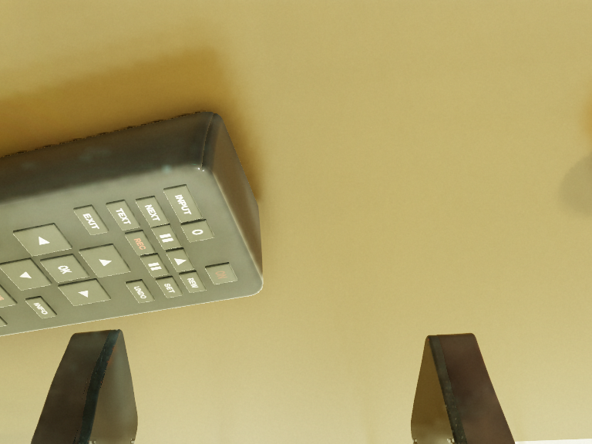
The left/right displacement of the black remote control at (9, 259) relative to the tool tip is 7.2cm left.
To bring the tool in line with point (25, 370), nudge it left.
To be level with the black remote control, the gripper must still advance 7.0cm.
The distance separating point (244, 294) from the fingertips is 8.9cm.
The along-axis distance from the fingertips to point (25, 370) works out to 12.1cm.
